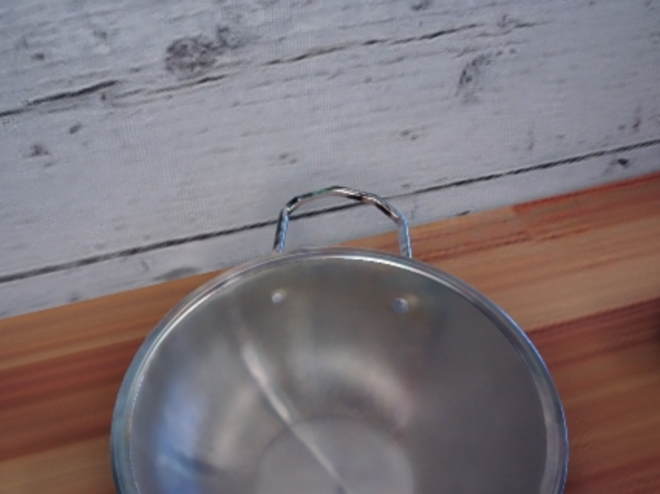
[request] Compute the norm of the vector from the spot at <509, 385> to the spot at <350, 462>. Use m. Roughly is fine.
[reply] around 0.04 meters
[request] What's the z-distance of the spot at <139, 399> from the camera (m)? Roughly is fine.
[reply] around 0.20 meters
[request] How do the spot at <283, 490> and the spot at <566, 281> compare, which is closer to the camera?
[reply] the spot at <283, 490>
[request] What depth does the camera see the spot at <410, 331> at (m)? Roughly is fine.
[reply] around 0.23 meters
[request] Which is the more faraway one, the spot at <130, 338> or the spot at <509, 385>?
[reply] the spot at <130, 338>
[request] how far away is the spot at <350, 462> from the camera in this shot
Use m. Roughly is fine.
[reply] around 0.22 meters
[request] what is distance between the spot at <566, 281> and the spot at <283, 490>
Use m. Roughly is fine.
[reply] around 0.10 meters
